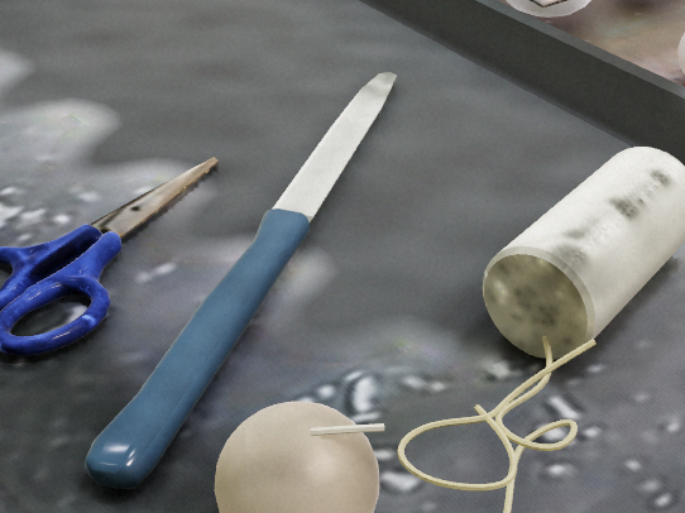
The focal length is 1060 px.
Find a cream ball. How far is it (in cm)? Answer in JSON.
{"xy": [306, 495], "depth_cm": 20.8}
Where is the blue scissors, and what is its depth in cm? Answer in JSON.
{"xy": [33, 272], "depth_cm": 29.5}
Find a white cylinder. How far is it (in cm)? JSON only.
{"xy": [542, 269], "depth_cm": 27.0}
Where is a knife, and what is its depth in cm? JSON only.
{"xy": [158, 396], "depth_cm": 25.2}
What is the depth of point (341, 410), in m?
0.268
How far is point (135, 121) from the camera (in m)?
0.379
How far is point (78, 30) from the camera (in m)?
0.436
